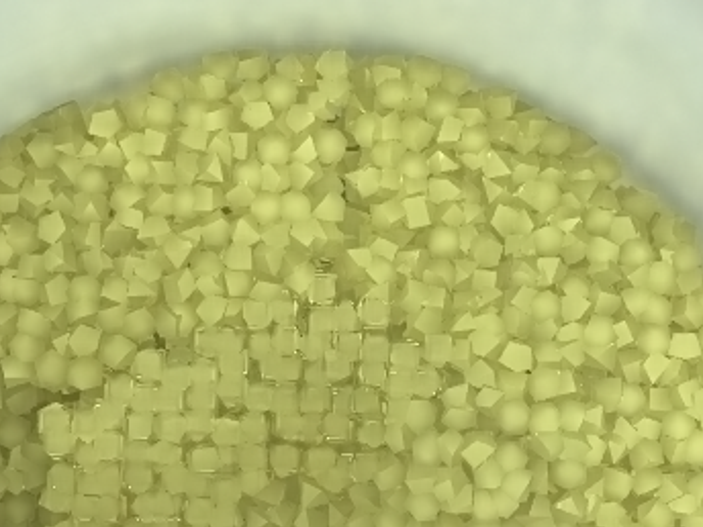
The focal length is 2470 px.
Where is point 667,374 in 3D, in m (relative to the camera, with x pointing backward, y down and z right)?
(-0.146, 0.007, 0.019)

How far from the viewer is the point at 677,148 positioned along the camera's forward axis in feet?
0.45

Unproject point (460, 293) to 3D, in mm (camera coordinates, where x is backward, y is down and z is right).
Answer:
(-148, 2, 7)

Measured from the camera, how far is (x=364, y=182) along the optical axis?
0.15 meters

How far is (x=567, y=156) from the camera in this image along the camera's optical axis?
152mm

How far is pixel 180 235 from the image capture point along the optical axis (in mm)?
148

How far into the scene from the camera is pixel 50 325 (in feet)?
0.49

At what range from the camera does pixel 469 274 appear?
14.7 centimetres

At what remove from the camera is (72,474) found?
5.84 inches

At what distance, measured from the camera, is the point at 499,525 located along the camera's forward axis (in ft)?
0.47

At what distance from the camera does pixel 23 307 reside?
0.15 metres
